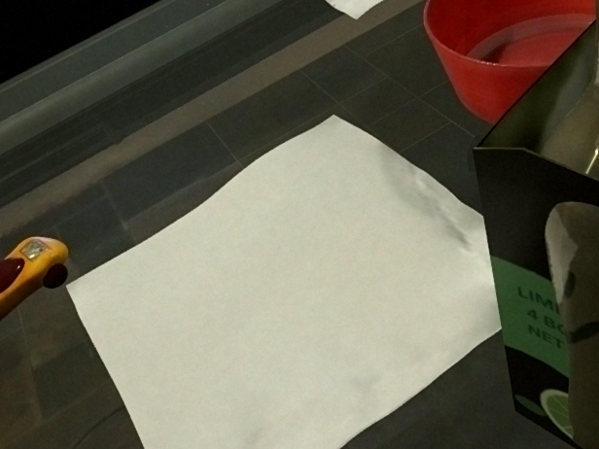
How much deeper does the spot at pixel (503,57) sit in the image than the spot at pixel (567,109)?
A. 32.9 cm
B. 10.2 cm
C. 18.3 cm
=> C. 18.3 cm
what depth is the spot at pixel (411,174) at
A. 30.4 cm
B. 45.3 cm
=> A. 30.4 cm
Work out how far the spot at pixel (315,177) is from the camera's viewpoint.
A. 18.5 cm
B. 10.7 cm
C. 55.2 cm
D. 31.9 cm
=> D. 31.9 cm
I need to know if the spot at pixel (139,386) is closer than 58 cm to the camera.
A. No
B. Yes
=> B. Yes
